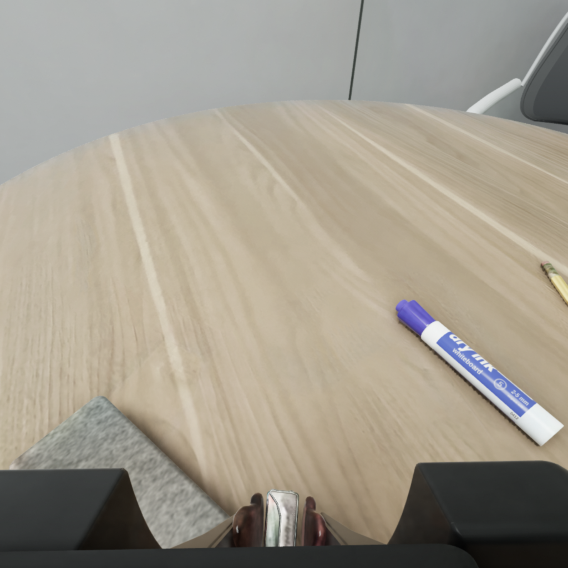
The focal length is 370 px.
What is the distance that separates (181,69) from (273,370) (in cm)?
84.7

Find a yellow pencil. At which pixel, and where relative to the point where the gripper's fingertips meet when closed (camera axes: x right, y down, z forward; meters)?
(560, 284), offset (0.236, -0.091, 0.171)

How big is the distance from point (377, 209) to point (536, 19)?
1.11 meters

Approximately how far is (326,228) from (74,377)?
254mm

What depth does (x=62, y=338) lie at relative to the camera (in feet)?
0.88

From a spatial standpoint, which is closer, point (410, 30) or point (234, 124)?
point (234, 124)

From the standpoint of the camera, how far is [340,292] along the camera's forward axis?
308 millimetres

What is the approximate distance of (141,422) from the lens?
222 mm

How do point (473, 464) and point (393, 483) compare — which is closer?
point (473, 464)

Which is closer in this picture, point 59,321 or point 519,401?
point 519,401

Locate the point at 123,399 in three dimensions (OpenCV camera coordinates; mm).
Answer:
(-101, 73, 233)

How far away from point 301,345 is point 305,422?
5.8cm

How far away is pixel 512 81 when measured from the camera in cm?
91.8

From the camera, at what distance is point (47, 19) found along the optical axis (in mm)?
723

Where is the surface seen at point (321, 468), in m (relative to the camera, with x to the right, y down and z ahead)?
(0.021, 0.103, 0.205)

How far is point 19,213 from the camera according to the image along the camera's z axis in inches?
15.13

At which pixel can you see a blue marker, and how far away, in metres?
[449,351], 0.248 metres

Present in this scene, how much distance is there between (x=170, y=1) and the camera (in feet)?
2.51

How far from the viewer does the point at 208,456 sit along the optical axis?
0.683 feet
